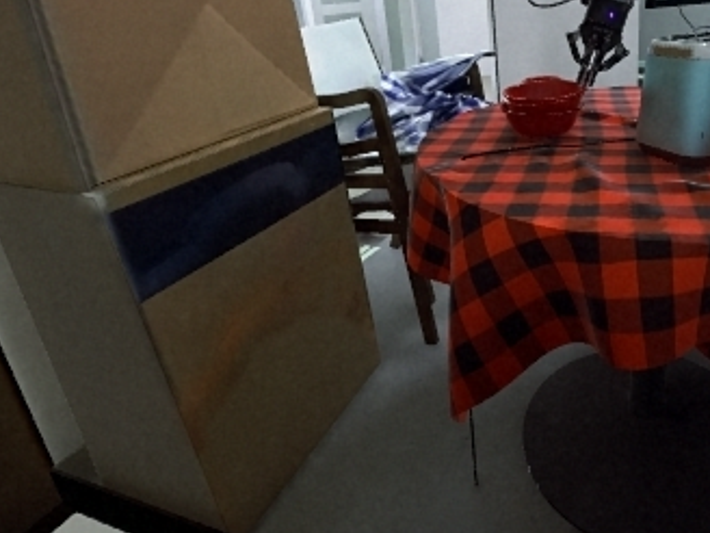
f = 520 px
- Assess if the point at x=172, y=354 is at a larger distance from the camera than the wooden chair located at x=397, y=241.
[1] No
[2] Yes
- [1]
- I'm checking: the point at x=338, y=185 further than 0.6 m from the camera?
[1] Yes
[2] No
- [1]
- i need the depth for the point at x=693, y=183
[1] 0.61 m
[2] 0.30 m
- [1]
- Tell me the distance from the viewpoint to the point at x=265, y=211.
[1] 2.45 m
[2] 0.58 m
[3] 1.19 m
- [3]
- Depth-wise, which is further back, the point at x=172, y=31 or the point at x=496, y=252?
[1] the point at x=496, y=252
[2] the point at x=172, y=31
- [2]
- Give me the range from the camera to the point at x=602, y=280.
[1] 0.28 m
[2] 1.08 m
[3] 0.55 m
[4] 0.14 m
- [3]
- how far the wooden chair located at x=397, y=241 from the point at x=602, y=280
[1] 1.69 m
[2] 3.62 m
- [1]
